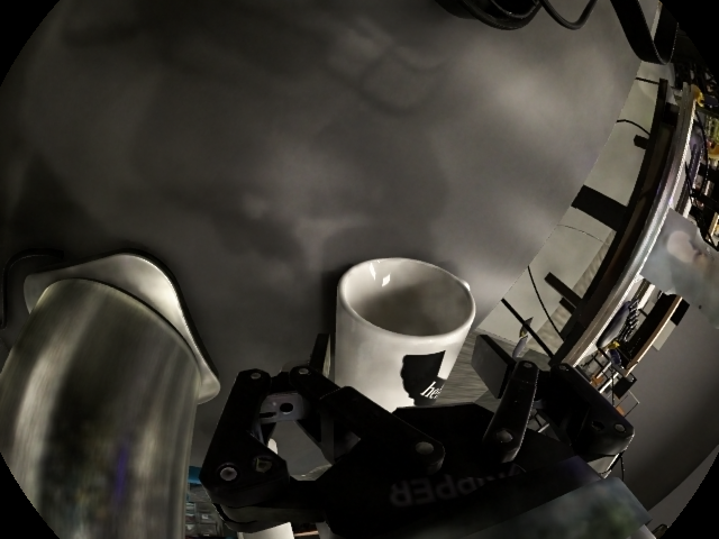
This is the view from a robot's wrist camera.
From the point at (136, 293), how far is the point at (384, 377) (centimeters)? Just the number. -> 16.3
Which of these two is further from the camera: the point at (389, 527), the point at (63, 255)? -> point at (63, 255)
Find the depth of the point at (136, 293). Give it in centimeters. Just the number. -> 13.7
Which sits closer to the camera, the point at (324, 184) or the point at (305, 344), in this frame? -> point at (324, 184)
Depth of the point at (384, 377) from the viewer (centimeters)? Just the number. -> 14.8
I'd like the distance from the camera to the point at (220, 347). Give it in centimeters. Just the number. -> 20.1
